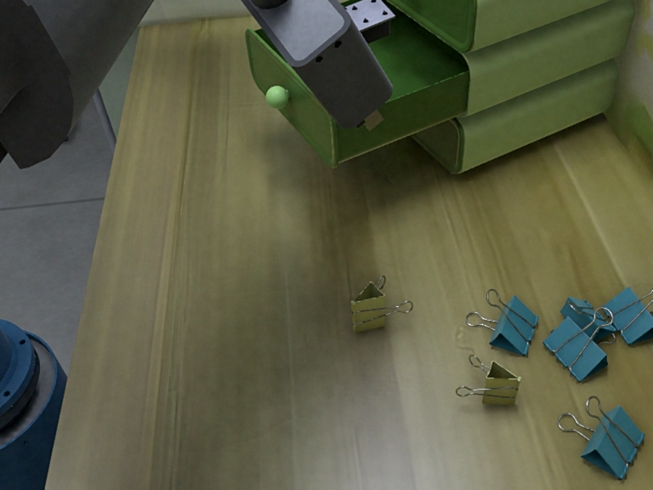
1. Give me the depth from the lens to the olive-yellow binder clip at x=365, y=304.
approx. 59.5 cm
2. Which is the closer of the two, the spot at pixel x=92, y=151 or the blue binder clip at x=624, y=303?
the blue binder clip at x=624, y=303
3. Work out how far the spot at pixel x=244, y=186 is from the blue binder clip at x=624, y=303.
approx. 40.1 cm
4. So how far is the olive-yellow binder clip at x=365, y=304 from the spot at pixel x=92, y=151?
approx. 167.9 cm
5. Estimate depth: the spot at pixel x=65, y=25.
approx. 15.9 cm
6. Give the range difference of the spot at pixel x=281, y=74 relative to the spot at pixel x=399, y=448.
approx. 14.5 cm
